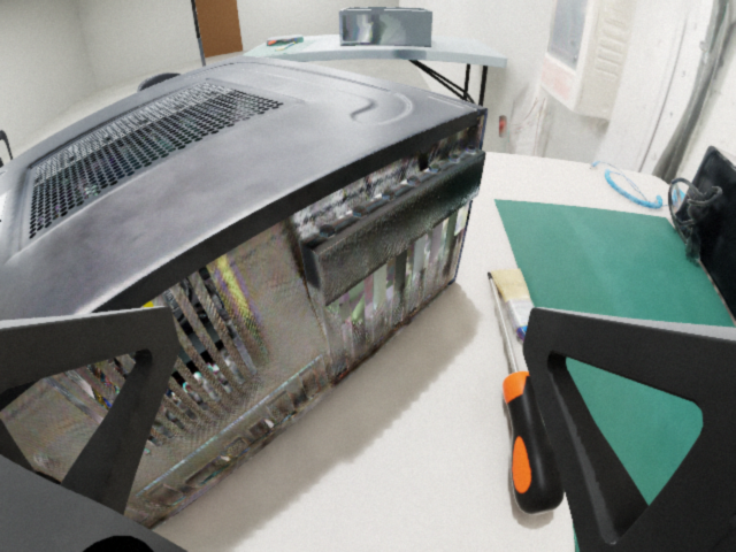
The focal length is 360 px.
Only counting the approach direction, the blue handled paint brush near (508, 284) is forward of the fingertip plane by 21.0 cm.
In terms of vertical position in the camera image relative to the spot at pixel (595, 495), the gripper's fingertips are further up.
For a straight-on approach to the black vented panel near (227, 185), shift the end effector 5.4 cm left and 3.2 cm up.
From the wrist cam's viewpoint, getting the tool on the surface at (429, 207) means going up.
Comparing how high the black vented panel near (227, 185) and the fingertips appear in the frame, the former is higher.
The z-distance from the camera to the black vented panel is 13.8 cm.
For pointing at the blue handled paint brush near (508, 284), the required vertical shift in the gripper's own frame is down.
